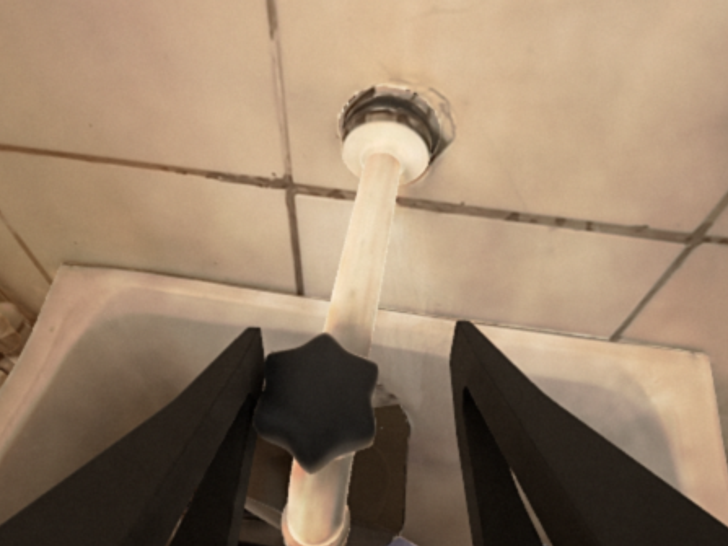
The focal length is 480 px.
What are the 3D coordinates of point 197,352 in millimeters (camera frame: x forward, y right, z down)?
(405, -140, 66)

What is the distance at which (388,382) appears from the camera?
392 mm

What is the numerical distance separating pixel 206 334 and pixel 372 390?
304 millimetres

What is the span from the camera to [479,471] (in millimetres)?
98

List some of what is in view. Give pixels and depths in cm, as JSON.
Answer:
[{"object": "black tap knob", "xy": [337, 390], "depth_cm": 10.5}, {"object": "white tap", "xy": [391, 129], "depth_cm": 20.9}]

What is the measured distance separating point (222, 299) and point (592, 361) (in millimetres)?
263

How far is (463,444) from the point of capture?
0.344 ft

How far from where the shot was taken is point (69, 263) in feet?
1.21

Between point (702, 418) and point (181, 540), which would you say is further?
point (702, 418)

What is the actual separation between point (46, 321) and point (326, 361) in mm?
332

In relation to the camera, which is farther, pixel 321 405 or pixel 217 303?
pixel 217 303

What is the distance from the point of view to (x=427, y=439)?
1.500 feet

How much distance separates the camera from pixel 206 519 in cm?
9.5

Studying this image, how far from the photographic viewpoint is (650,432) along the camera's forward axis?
33.8cm

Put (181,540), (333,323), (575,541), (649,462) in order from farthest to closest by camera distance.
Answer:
(649,462)
(333,323)
(181,540)
(575,541)

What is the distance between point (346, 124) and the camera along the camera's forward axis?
222mm

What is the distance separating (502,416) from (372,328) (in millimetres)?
85

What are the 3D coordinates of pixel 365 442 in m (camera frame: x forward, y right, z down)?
(0.107, 0.000, 0.037)
